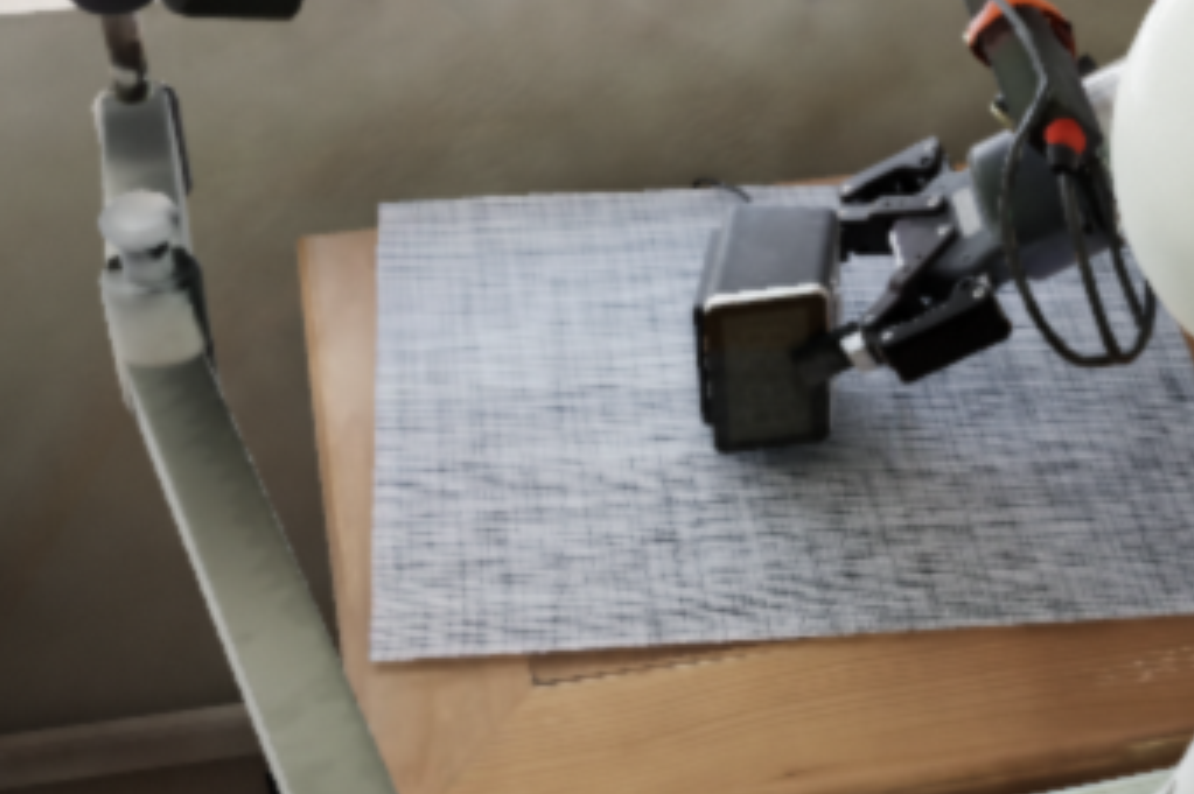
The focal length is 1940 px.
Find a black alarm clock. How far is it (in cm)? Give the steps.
Pixel: (775, 278)
Edge pixels: (768, 207), (768, 446)
Apparent size = 446 − 207 = 239 px
Real size ≈ 12.1 cm
Distance = focal length × real size ÷ apparent size = 1940 × 12.1 ÷ 239 = 98.2 cm
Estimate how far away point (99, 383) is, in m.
1.289
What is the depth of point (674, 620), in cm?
92.6
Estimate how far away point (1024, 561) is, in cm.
95.8
